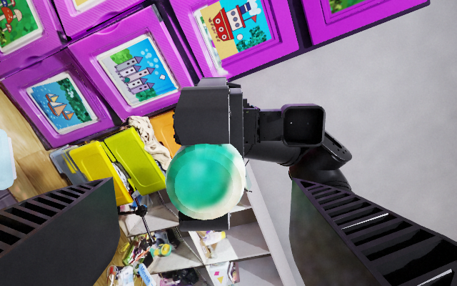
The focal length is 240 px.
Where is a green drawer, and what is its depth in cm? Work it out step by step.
Position in the image: (143, 164)
Edges: (119, 132), (158, 190)
Apparent size = √((158 − 119)² + (190 − 132)²) = 70 px
Actual size ≈ 31.3 cm
Depth = focal length × actual size / apparent size = 240 × 31.3 / 70 = 107.3 cm
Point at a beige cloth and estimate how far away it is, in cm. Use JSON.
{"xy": [153, 149], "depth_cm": 104.6}
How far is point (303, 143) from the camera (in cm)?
29.0
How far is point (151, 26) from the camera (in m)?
0.82
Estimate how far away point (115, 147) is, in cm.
103.6
